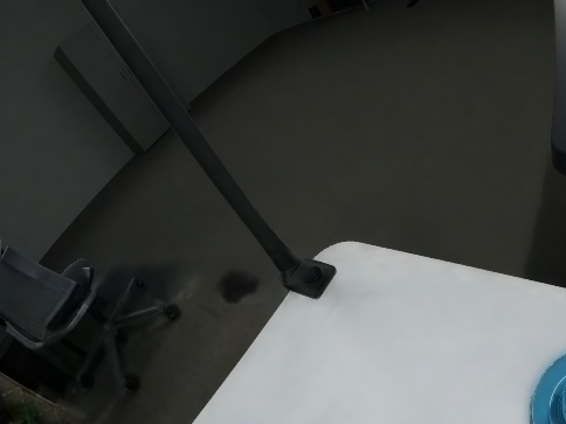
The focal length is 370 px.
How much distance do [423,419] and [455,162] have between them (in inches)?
58.59

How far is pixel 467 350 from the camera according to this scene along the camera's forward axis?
27.9 cm

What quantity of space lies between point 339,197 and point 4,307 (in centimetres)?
160.3

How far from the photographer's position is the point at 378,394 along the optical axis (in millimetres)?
294

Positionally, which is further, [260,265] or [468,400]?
[260,265]

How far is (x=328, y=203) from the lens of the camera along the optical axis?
5.848 ft

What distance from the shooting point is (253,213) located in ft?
1.341

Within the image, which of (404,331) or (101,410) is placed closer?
(404,331)

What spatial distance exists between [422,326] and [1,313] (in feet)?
5.048

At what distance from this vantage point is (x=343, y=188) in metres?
1.808

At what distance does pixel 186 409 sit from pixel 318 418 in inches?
47.95

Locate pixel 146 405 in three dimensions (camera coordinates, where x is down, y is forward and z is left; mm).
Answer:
(860, 1385, 606)

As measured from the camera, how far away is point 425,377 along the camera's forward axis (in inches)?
11.12

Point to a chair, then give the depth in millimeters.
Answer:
(29,297), 1234 millimeters

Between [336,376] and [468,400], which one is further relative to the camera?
[336,376]

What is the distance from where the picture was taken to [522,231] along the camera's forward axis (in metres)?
1.106

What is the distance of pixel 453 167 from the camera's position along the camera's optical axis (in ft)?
4.963

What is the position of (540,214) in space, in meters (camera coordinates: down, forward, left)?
(-0.006, 1.105, -0.942)
